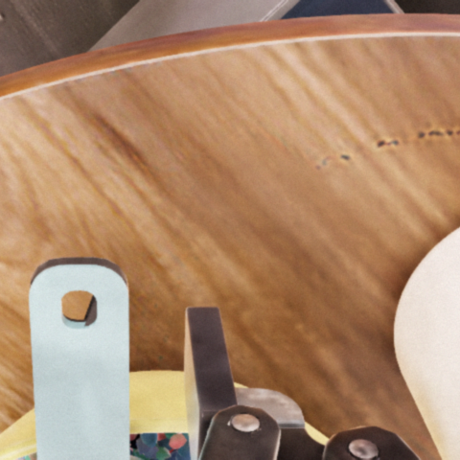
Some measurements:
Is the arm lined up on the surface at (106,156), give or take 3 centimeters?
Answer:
Yes.
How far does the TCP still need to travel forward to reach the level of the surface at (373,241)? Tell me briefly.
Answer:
About 6.9 centimeters, forward only.
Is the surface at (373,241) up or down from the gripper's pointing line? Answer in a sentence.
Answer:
Go down.
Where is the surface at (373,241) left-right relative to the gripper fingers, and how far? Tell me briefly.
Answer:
8.2 centimeters to the right or so.
